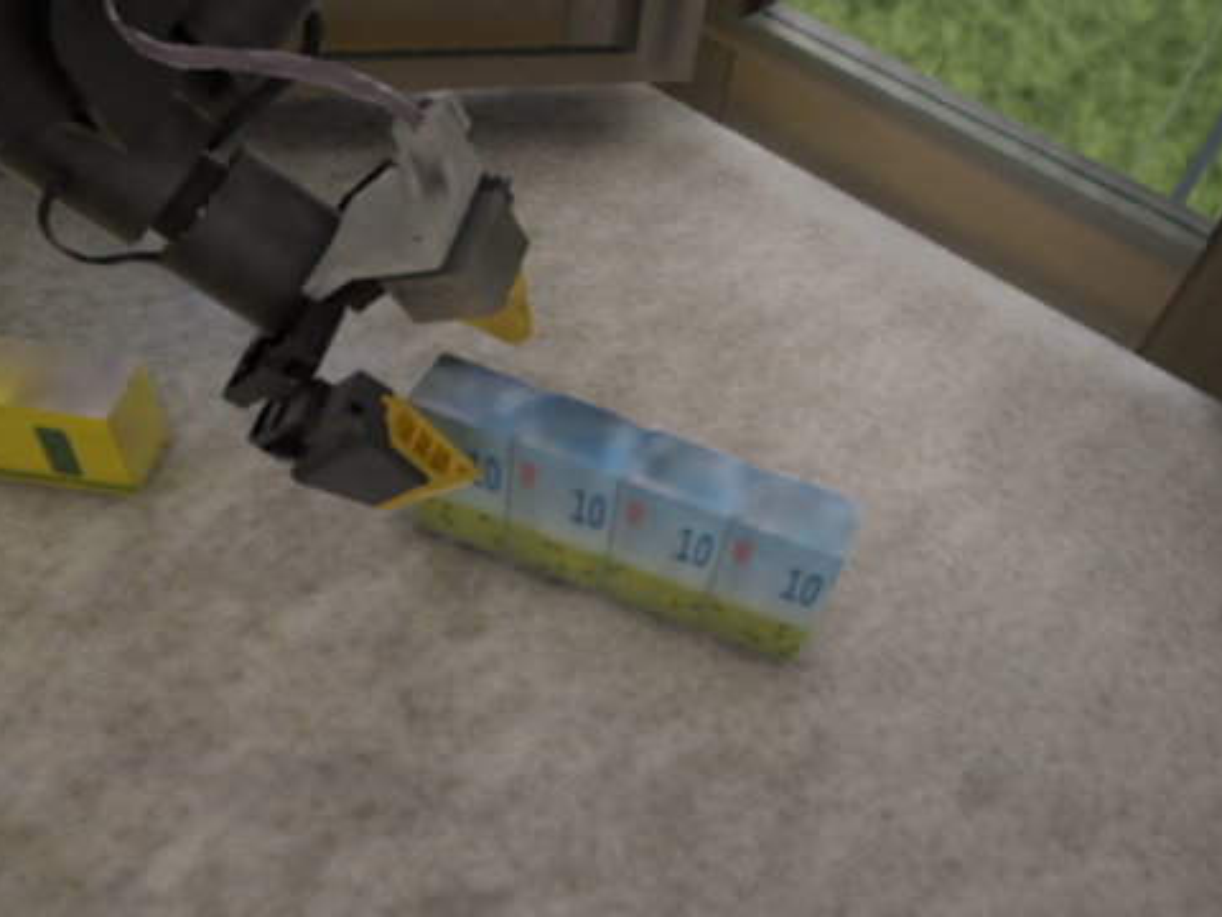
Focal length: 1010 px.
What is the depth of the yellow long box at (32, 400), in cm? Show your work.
Real span ≈ 6.6 cm
Opposite edges: (22, 480), (40, 343)
Apparent span = √((40 - 22)² + (480 - 343)²) = 138 px
Depth = focal length × real span / apparent span = 1010 × 6.6 / 138 = 48.3 cm
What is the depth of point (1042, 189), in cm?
68.8
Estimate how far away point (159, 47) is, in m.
0.277
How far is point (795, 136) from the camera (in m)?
0.779
